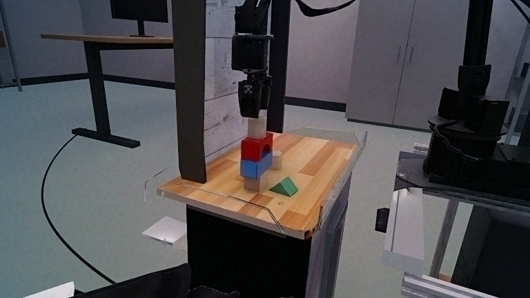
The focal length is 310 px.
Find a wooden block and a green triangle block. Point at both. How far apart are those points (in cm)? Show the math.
Wooden block: at (253, 186), depth ≈ 49.4 cm
Green triangle block: at (288, 185), depth ≈ 49.4 cm
Gap in the image plane ≈ 5.5 cm
Depth gap = 49.4 − 49.4 = 0.0 cm
Distance = √(gap in the image plane² + depth gap²) = √(5.5² + 0.0²) = 5.5 cm
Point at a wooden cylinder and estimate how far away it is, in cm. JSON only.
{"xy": [259, 126], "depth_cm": 46.1}
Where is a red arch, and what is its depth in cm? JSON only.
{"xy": [251, 150], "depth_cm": 45.8}
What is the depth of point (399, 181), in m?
0.495
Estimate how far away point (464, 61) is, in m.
0.455
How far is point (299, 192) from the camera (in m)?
0.498
